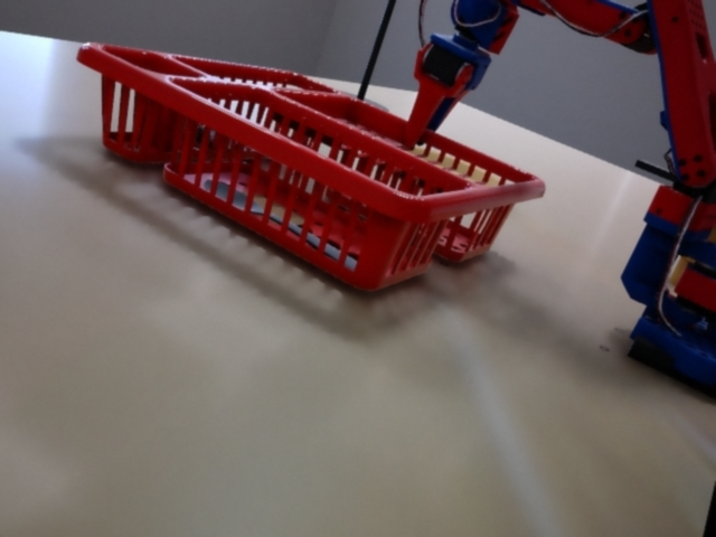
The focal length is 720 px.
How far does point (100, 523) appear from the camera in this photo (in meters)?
0.211

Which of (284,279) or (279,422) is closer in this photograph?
(279,422)

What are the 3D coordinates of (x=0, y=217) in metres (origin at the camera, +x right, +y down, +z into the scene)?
(-0.186, -0.026, 0.373)

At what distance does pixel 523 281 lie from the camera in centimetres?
57.1

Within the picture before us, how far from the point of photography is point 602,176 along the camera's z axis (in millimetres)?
1362

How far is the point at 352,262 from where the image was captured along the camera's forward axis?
0.457 m

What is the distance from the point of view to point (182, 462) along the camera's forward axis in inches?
9.72

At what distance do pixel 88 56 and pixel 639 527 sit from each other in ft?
1.428

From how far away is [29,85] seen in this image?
2.057ft

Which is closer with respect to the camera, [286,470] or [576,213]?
[286,470]

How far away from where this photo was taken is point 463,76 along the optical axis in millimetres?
604

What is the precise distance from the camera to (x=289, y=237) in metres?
0.452

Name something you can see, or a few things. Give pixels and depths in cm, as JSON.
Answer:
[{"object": "red dish rack", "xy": [380, 253], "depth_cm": 42.3}]

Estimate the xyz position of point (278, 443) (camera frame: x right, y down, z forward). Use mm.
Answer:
(-31, 67, 274)

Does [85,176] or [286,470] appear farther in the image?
[85,176]

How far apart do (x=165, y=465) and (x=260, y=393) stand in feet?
0.215

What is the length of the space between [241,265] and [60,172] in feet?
0.467

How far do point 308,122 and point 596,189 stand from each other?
76.3cm
